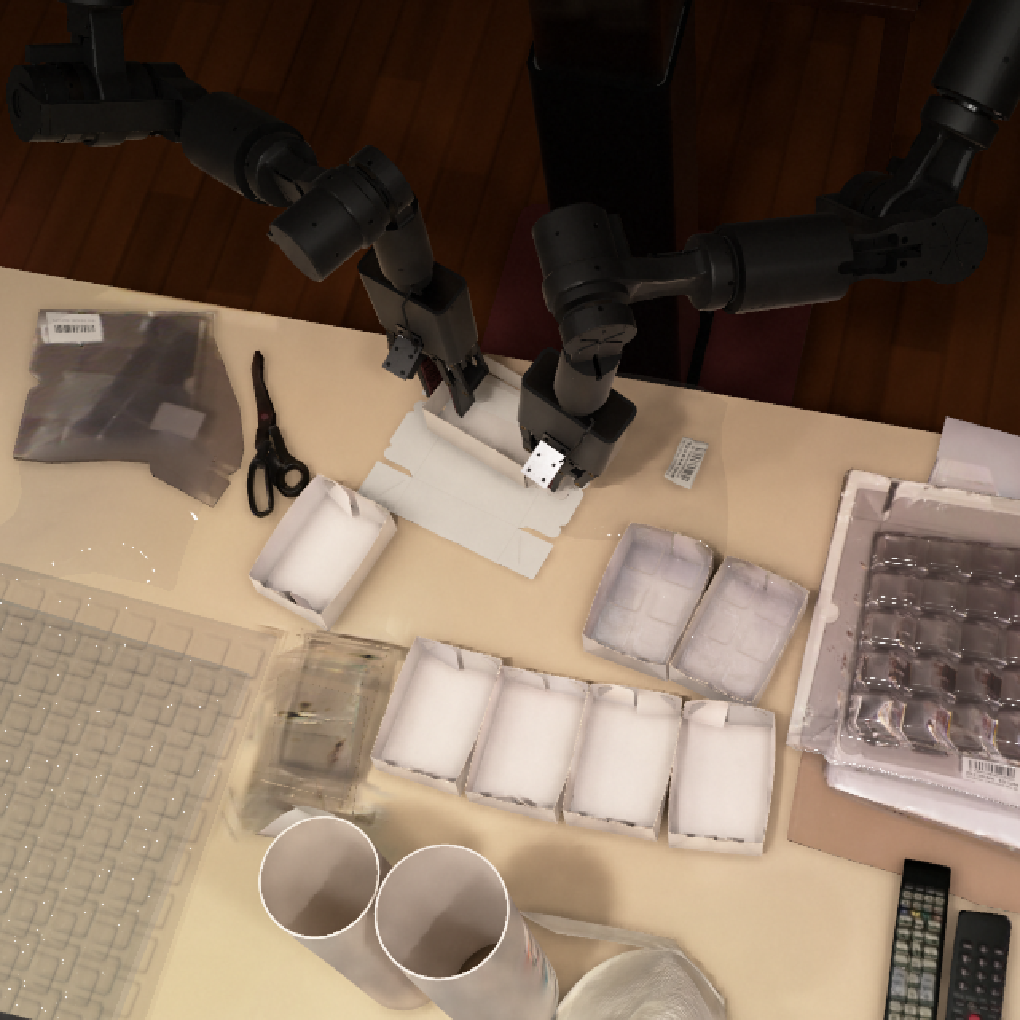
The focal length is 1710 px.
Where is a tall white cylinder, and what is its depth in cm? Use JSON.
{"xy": [458, 893], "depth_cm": 129.0}
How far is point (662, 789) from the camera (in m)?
1.534
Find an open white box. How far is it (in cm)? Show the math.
Position in the image: (553, 708)
Edge pixels: (510, 811), (544, 674)
Apparent size = √((544 − 510)² + (811 − 674)²) = 141 px
Physical size ≈ 12.5 cm
Depth = focal length × physical size / apparent size = 1710 × 12.5 / 141 = 151.6 cm
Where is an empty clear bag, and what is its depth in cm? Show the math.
Position in the image: (120, 512)
Edge pixels: (19, 500), (199, 511)
Apparent size = √((199 − 19)² + (511 − 500)²) = 180 px
Physical size ≈ 18.1 cm
Depth = focal length × physical size / apparent size = 1710 × 18.1 / 180 = 172.0 cm
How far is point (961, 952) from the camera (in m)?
1.444
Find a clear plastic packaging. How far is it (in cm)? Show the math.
Position in the image: (327, 741)
Edge pixels: (272, 738), (359, 752)
Apparent size = √((359 − 272)² + (752 − 738)²) = 88 px
Physical size ≈ 7.9 cm
Depth = focal length × physical size / apparent size = 1710 × 7.9 / 88 = 153.5 cm
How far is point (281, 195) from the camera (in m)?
1.422
